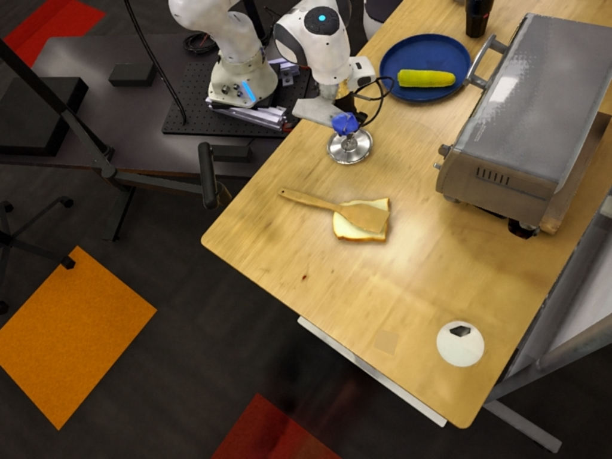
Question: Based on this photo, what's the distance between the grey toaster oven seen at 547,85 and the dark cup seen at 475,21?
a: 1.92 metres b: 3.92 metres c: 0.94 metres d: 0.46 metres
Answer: d: 0.46 metres

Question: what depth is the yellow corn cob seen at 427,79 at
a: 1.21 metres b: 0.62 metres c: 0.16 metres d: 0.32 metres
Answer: a: 1.21 metres

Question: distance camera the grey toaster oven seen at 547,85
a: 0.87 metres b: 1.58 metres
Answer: a: 0.87 metres

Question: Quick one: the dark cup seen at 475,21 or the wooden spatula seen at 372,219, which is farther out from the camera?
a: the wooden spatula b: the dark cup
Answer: b: the dark cup

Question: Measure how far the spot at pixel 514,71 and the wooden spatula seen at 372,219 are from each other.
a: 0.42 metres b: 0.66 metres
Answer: a: 0.42 metres

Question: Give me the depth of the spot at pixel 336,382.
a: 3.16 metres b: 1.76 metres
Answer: b: 1.76 metres

